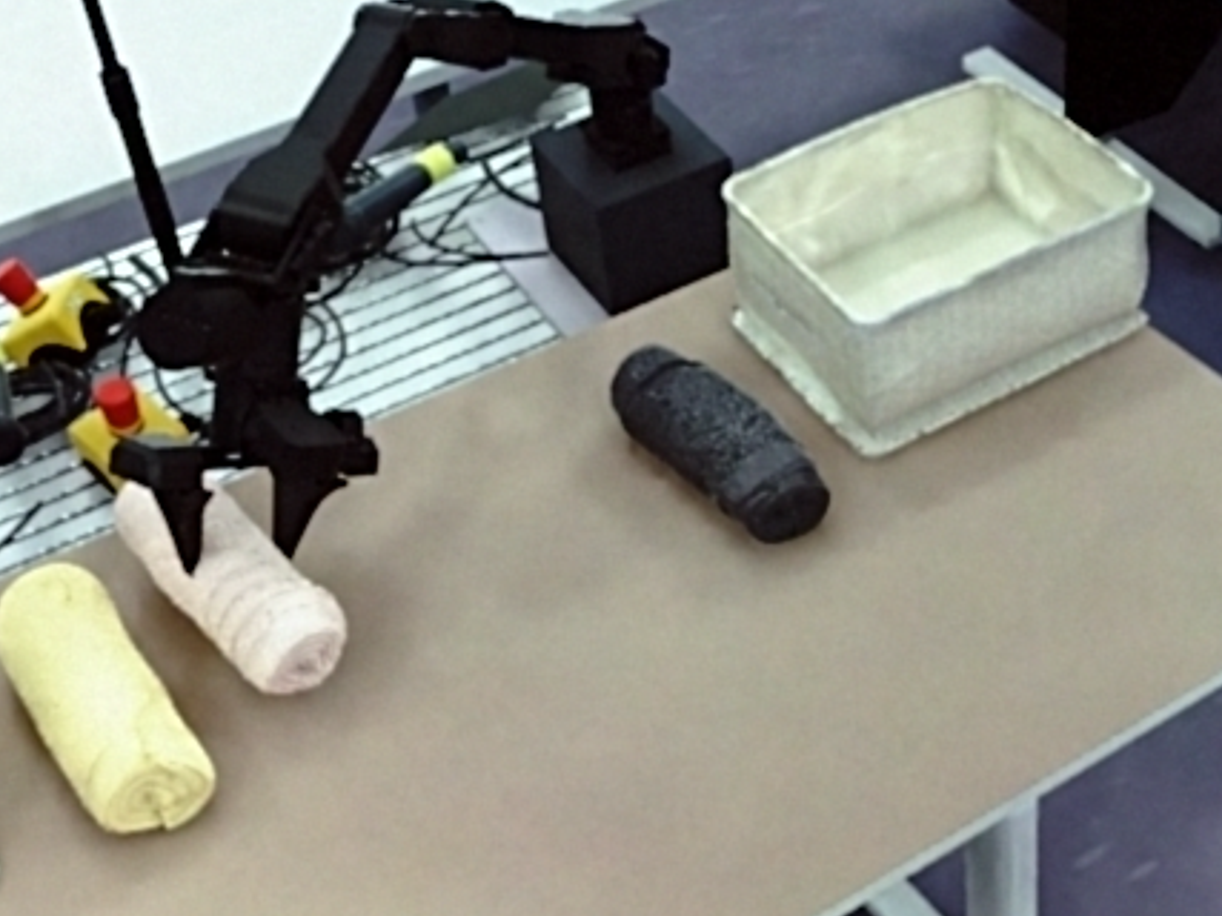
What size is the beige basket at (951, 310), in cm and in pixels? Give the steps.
Physical size ≈ 34.4 cm
Edges: (750, 343), (1127, 164)
Size in the image = sqrt((1127 - 750)^2 + (343 - 164)^2) = 417 px
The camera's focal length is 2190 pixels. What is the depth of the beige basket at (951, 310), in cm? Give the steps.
Distance from the camera = focal length * physical size / size in the image = 2190 * 34.4 / 417 = 180.7 cm
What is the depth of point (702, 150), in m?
2.04
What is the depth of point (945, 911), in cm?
246.6
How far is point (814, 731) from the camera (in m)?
1.52
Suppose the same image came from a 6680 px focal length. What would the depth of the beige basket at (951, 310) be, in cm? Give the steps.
Distance from the camera = focal length * physical size / size in the image = 6680 * 34.4 / 417 = 551.1 cm
